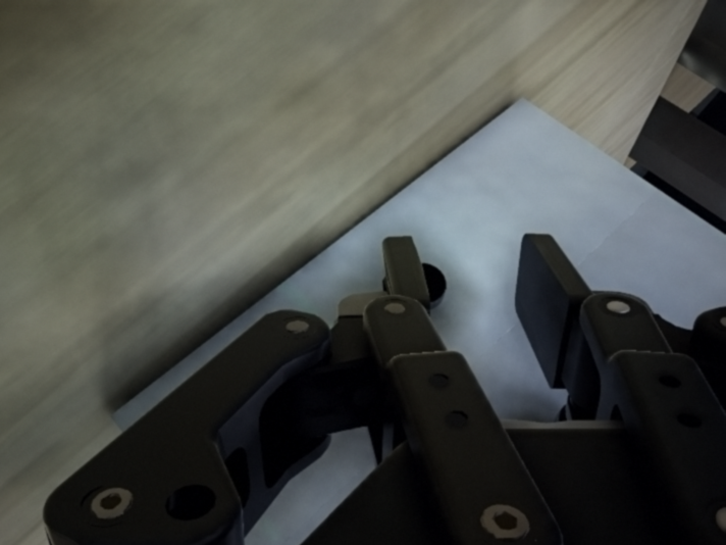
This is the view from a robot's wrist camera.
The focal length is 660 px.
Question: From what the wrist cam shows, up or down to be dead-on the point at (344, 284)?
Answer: Down.

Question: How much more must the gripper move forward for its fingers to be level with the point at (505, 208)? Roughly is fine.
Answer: ~4 centimeters.

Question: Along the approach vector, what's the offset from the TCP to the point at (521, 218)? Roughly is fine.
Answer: ~3 centimeters.

